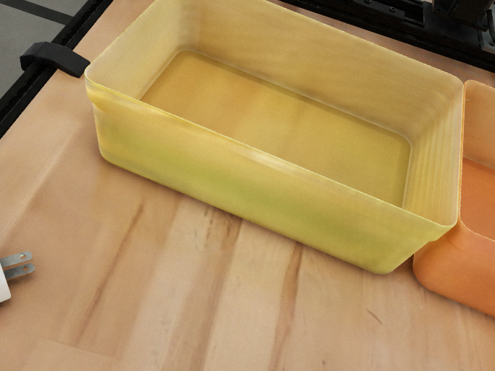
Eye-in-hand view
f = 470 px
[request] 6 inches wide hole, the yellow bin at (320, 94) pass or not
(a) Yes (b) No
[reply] (b)
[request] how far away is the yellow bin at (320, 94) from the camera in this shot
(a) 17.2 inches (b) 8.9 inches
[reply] (a)
